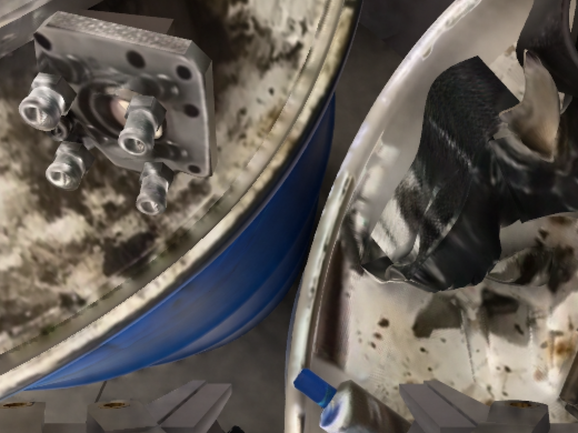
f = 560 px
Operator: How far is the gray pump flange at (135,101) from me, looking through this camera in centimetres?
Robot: 22.0 cm
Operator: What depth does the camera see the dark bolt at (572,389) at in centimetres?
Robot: 26.3 cm
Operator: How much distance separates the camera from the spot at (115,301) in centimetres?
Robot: 28.4 cm
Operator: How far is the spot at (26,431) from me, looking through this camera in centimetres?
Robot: 9.0 cm
